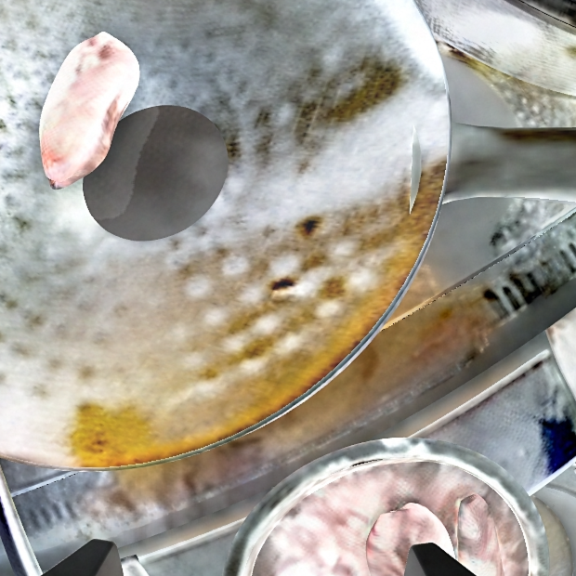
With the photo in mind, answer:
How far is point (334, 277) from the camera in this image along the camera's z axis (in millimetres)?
148

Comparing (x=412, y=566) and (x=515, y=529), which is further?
(x=515, y=529)

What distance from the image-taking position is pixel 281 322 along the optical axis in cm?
14.8

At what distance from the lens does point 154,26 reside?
0.194 meters

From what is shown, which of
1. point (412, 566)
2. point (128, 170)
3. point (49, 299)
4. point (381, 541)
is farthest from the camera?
point (381, 541)

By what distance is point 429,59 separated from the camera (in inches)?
5.79

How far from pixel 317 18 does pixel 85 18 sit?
10.9 cm

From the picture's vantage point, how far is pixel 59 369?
149 millimetres

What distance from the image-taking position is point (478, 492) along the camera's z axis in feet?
0.727

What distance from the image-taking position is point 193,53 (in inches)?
7.70

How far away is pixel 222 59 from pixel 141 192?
0.221 feet

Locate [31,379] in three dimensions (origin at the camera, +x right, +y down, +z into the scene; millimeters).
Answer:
(-83, 32, 143)

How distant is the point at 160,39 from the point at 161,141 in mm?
51

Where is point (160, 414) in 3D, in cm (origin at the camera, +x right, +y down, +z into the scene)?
(-3.6, 3.7, 13.4)

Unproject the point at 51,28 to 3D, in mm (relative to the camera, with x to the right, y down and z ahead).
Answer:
(-110, -118, 186)

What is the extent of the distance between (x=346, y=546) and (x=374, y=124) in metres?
0.196

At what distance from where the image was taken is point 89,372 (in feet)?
0.489

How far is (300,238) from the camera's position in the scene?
0.540 feet

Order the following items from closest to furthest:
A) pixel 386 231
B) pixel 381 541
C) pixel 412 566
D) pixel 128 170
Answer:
pixel 412 566, pixel 386 231, pixel 128 170, pixel 381 541

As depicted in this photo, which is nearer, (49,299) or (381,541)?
(49,299)

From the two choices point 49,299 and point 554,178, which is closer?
point 554,178

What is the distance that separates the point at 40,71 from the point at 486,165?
0.192m

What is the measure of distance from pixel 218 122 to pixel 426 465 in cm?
18.8
